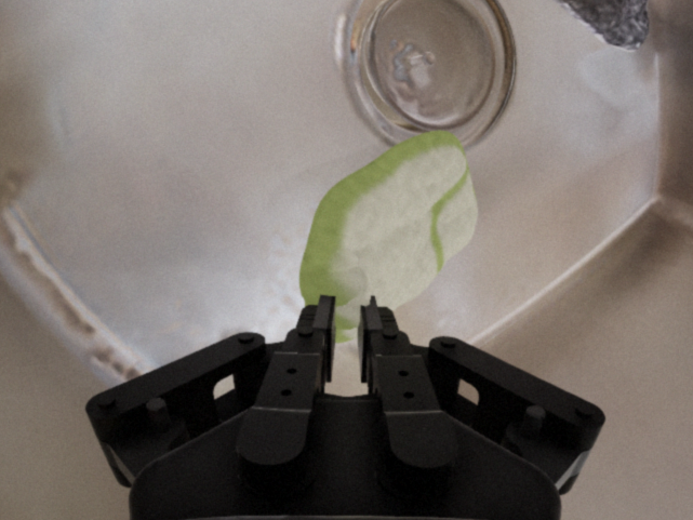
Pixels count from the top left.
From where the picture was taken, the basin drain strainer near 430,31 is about 19 centimeters away.
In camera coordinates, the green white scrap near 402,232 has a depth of 17 centimeters.
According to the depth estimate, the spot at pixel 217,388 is 20 centimeters from the camera.
